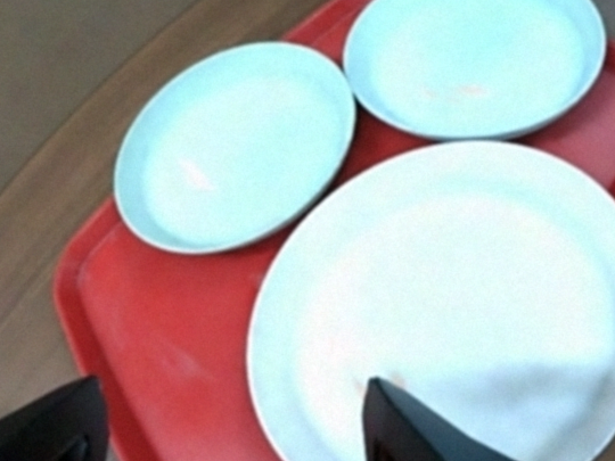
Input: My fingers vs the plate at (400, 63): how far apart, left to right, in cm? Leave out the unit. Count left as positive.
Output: -10.8
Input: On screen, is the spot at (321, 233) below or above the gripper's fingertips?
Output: above
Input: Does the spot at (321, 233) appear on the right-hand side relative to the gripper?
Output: yes
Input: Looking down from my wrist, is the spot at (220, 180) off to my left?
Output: yes
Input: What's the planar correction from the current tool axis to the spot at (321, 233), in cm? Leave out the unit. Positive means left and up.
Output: [-4.2, -1.3]
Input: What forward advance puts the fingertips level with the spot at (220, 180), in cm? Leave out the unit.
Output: 22.0
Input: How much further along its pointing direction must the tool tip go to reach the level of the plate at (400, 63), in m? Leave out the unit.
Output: 0.239
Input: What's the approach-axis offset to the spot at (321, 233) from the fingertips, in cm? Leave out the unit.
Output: 15.1
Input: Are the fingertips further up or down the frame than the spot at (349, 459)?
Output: up
